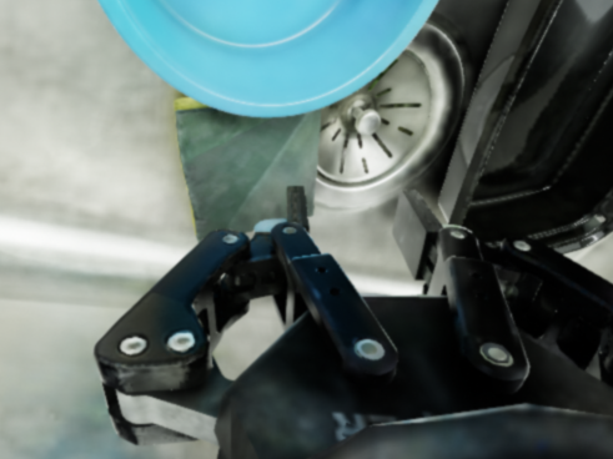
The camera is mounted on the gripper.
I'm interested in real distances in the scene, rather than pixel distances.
Distance between point (x=239, y=92) and point (x=307, y=87) please
Answer in a sentence.
Answer: The distance of point (x=239, y=92) from point (x=307, y=87) is about 3 cm.
I'd like to know the distance between point (x=453, y=79) and point (x=427, y=230). Answer in a sentence.
Answer: Point (x=427, y=230) lies at a distance from point (x=453, y=79) of about 13 cm.
the depth at point (x=239, y=92)? Answer in a sentence.
Answer: In camera coordinates, point (x=239, y=92) has a depth of 15 cm.
What distance separates point (x=427, y=230) from the camera? Answer in a sentence.
Answer: From the look of it, point (x=427, y=230) is 14 cm from the camera.
Distance from camera to point (x=378, y=263): does it exceed 24 cm? True or false?
Answer: true
